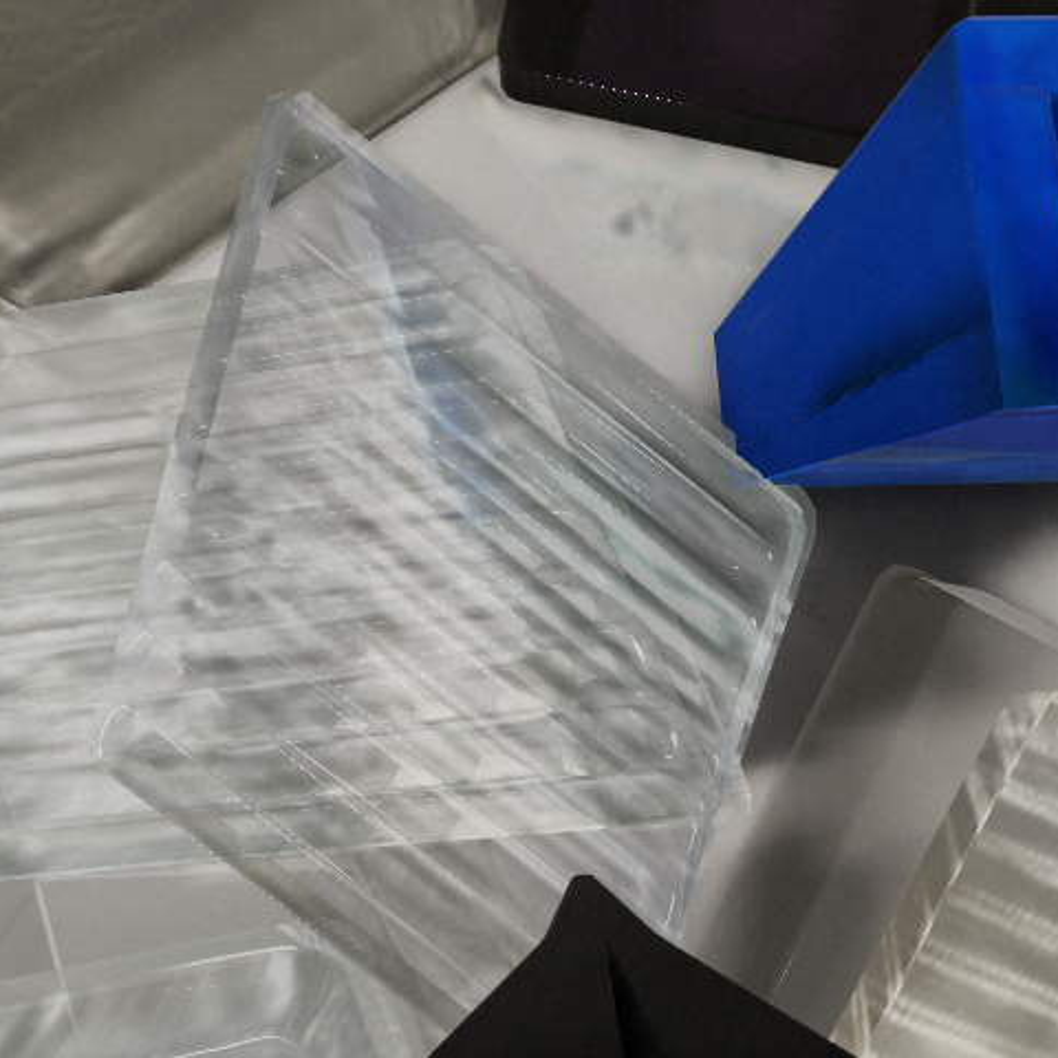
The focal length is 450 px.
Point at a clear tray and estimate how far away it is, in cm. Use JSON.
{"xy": [331, 380], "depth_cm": 10.8}
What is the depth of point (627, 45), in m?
0.13
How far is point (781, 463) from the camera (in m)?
0.10
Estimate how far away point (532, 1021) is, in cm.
3.9
